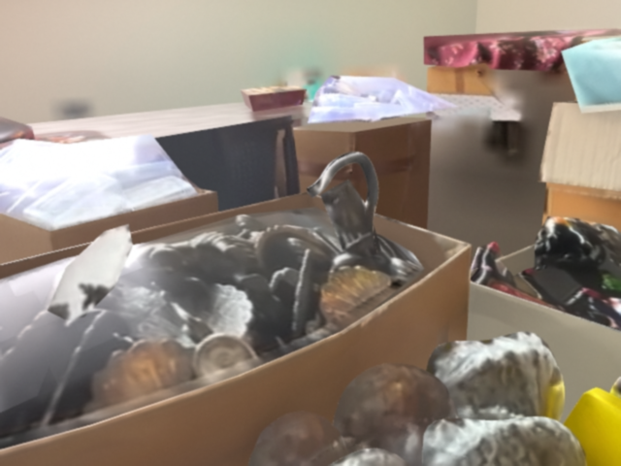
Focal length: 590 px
Operator: Report the depth value at the surface at (344, 196). Answer in m.
Robot: 0.507
Operator: Depth of the surface at (496, 362) from the viewer, in m?
Robot: 0.359
Operator: The surface at (537, 296) or the surface at (223, 463): which one is nearer the camera?
Robot: surface at (223, 463)
Operator: Find the distance between the surface at (616, 133) and the camera. Answer in m.
Robot: 0.617
Operator: Checking: how far is the surface at (573, 244) from my camera right now, in m?
Robot: 0.569
Operator: Determine the distance from the surface at (537, 296) to the surface at (223, 463). Answer in m.
Robot: 0.314
Operator: Please estimate how far the surface at (496, 362) lies from the surface at (616, 133). Answer in m.
Robot: 0.378
Operator: How much is the distance from the surface at (348, 250) to the surface at (344, 196), in m?
Robot: 0.047
